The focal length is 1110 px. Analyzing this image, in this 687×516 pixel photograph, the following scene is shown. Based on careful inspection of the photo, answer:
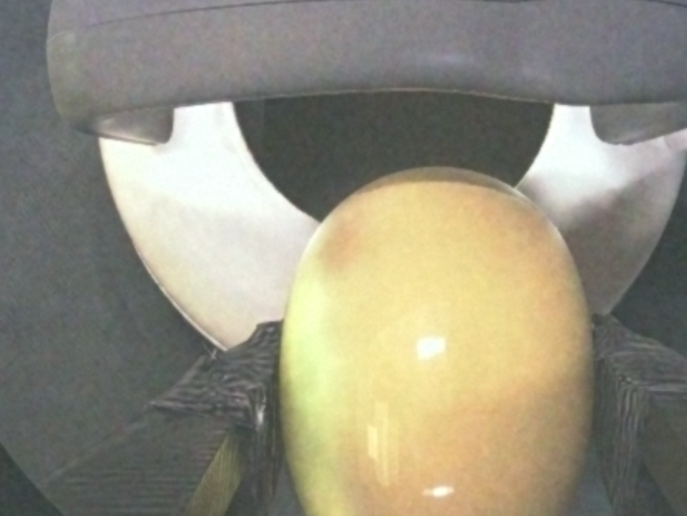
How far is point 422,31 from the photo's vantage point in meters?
0.126

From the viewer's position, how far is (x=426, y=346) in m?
0.130

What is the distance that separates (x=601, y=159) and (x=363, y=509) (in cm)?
8.0

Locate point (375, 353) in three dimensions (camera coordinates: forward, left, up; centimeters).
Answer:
(13.2, -0.4, -1.1)

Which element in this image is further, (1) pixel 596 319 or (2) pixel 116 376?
(2) pixel 116 376

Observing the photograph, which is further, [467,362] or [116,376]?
[116,376]

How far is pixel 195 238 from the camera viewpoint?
192 millimetres

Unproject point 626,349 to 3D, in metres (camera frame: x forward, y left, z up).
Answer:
(0.145, -0.038, -0.012)

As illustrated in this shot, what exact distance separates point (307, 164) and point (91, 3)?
0.106 metres

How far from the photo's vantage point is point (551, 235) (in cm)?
14.5

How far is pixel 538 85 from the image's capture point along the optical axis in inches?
5.01

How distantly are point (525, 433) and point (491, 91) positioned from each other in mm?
40

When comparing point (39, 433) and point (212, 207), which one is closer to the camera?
point (212, 207)

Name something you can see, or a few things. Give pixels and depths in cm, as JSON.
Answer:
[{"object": "smooth oval food", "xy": [429, 416], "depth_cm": 12.8}]

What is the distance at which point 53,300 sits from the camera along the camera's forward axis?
25.3cm

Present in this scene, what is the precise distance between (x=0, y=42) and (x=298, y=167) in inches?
2.87

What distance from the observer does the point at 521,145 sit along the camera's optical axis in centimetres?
24.4

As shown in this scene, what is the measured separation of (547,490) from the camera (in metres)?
0.132
